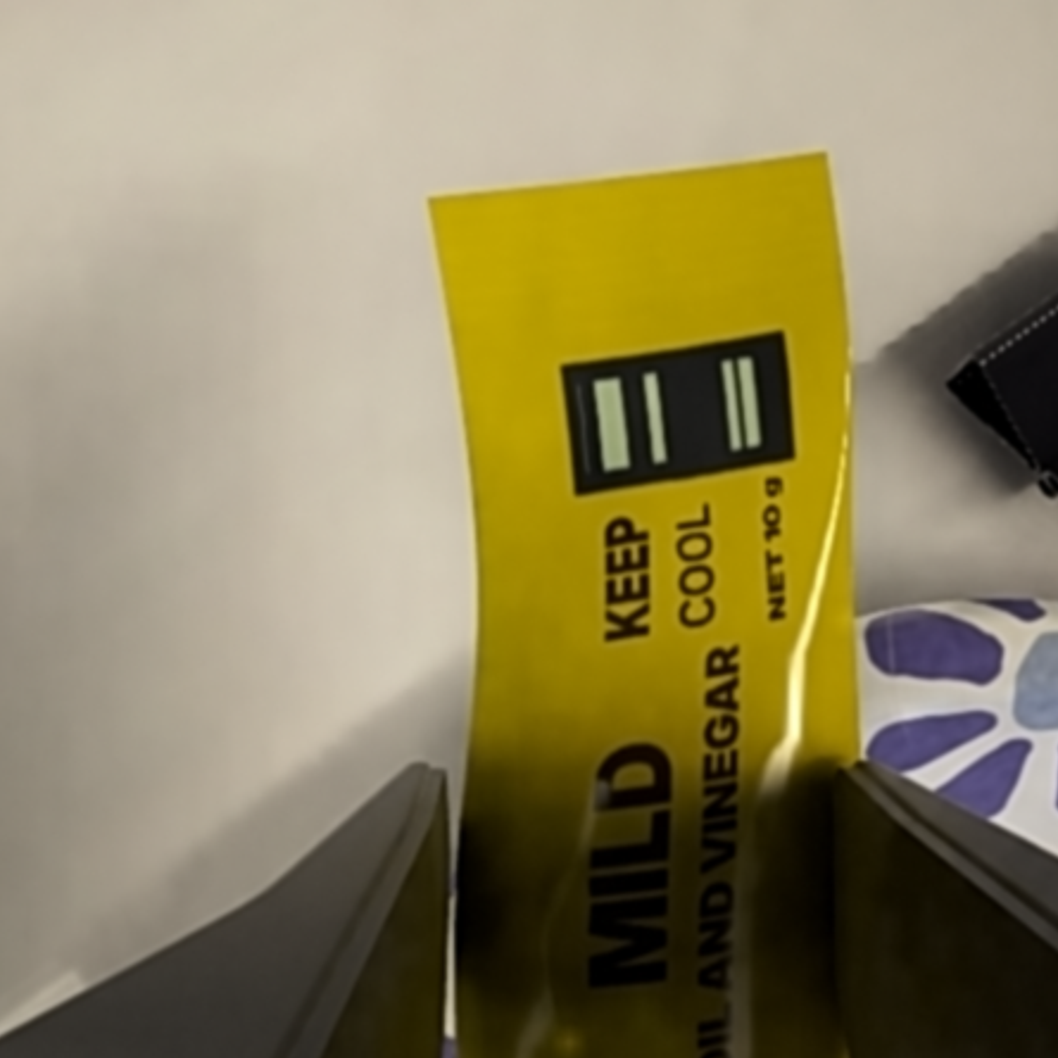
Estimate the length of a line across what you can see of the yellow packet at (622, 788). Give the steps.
Actual span ~ 2.6 cm
Edge pixels: (463, 792), (831, 784)
Span in pixels = sqrt((831 - 463)**2 + (792 - 784)**2) = 368 px
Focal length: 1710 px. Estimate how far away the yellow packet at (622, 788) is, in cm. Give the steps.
Depth = focal length * actual span / span in pixels = 1710 * 2.6 / 368 = 12.1 cm
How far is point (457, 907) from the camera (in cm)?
12.0
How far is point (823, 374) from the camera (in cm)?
12.4
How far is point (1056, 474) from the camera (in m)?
0.20
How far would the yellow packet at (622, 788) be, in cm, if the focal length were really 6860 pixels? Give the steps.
Depth = focal length * actual span / span in pixels = 6860 * 2.6 / 368 = 48.5 cm
